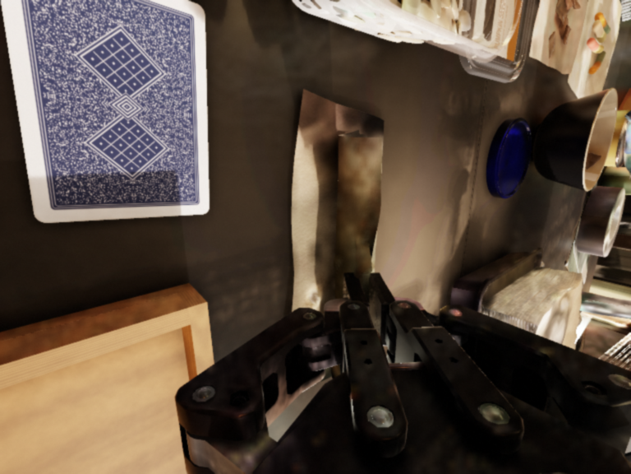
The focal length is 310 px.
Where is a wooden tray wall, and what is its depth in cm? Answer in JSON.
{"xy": [29, 350], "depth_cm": 10.2}
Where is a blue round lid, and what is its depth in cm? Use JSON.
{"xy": [500, 161], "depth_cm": 32.7}
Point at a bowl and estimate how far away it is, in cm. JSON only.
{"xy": [556, 163], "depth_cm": 35.8}
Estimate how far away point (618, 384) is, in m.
0.082
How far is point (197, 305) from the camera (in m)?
0.131
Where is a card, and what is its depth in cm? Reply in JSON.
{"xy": [119, 145], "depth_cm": 12.1}
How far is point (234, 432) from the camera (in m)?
0.075
